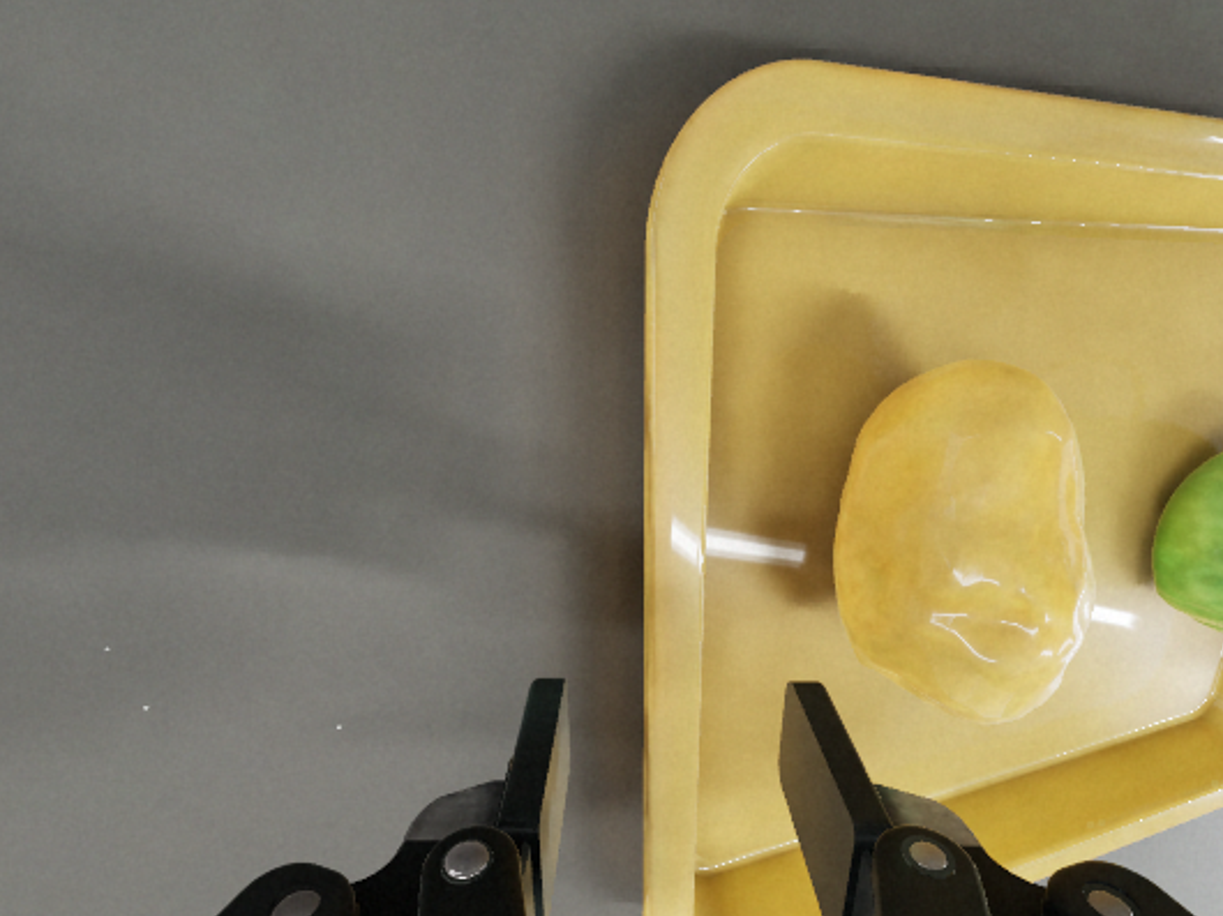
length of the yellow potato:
87 mm.
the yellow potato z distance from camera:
141 mm.
